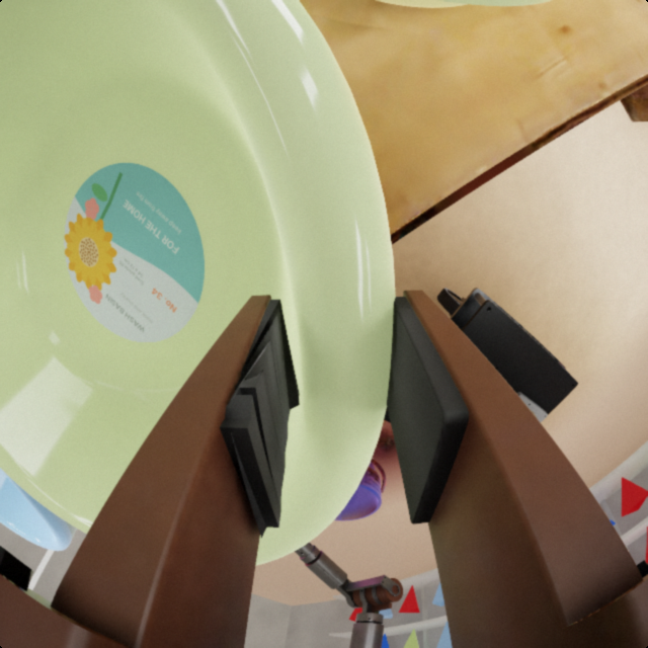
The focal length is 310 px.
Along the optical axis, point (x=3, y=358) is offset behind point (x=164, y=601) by 6 inches.
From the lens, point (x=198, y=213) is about 7 inches away.
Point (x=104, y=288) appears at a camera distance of 8 inches.
